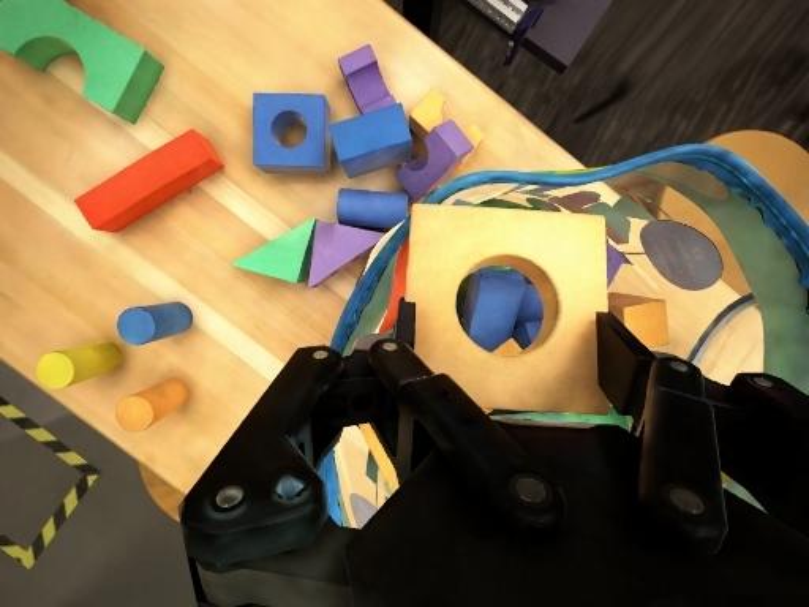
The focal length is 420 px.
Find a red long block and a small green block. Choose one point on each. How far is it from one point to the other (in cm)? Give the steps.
Red long block: at (174, 162), depth ≈ 44.0 cm
Small green block: at (288, 258), depth ≈ 44.7 cm
Offset in the image plane ≈ 15.6 cm
Depth offset = 44.7 − 44.0 = 0.7 cm
Distance = √(offset in the image plane² + depth offset²) = √(15.6² + 0.7²) = 15.6 cm
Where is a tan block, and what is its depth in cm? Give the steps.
Pixel: (577, 241)
Edge pixels: (504, 409), (514, 208)
Size in pixels = √((514 − 504)² + (409 − 208)²) = 201 px
Actual size ≈ 7.4 cm
Depth = focal length × actual size ÷ size in pixels = 420 × 7.4 ÷ 201 = 15.5 cm
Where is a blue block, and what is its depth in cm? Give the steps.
Pixel: (359, 144)
Edge pixels: (336, 152), (408, 130)
Size in pixels = √((408 − 336)² + (152 − 130)²) = 75 px
Actual size ≈ 7.3 cm
Depth = focal length × actual size ÷ size in pixels = 420 × 7.3 ÷ 75 = 40.9 cm
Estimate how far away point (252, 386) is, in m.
0.49
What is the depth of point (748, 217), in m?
0.23
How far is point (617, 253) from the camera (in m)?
0.35
